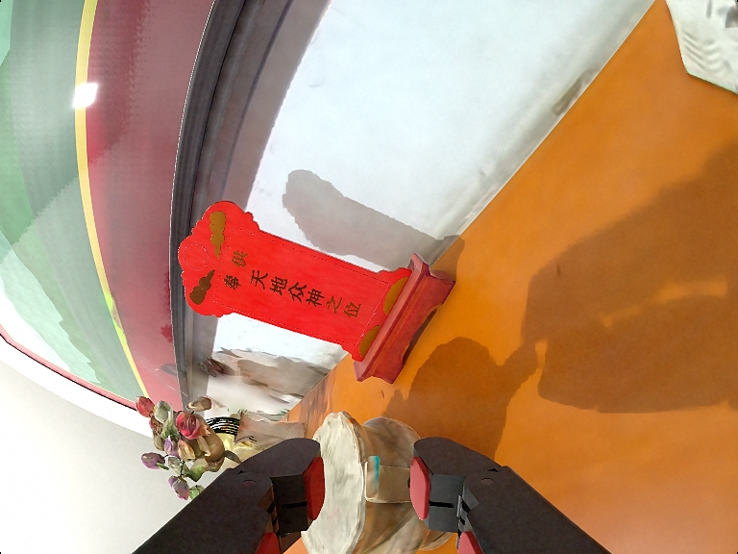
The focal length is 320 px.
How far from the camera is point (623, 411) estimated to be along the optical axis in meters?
0.146

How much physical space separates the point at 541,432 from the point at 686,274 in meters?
0.156

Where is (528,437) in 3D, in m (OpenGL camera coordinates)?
(0.127, -0.128, -0.209)

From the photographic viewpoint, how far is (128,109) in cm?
22.7

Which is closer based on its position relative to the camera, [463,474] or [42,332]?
[463,474]

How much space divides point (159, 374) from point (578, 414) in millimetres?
919

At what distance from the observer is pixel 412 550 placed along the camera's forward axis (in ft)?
0.626

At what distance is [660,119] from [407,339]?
376 mm

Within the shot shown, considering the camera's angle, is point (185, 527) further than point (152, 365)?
No

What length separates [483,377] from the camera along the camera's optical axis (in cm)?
28.2

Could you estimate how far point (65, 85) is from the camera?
18.7cm

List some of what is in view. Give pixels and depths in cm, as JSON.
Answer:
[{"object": "artificial flower bouquet", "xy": [174, 438], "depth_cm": 54.0}, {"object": "red tablet stand", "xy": [359, 305], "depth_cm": 38.8}]

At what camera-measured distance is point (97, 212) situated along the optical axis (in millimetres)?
320

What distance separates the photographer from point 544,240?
0.266 m

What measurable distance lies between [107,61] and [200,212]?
22.7 centimetres

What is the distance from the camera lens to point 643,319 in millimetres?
155

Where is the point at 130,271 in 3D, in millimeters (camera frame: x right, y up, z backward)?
(-383, 8, -408)

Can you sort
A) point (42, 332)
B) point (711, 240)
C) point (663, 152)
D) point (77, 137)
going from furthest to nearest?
point (42, 332) → point (77, 137) → point (663, 152) → point (711, 240)
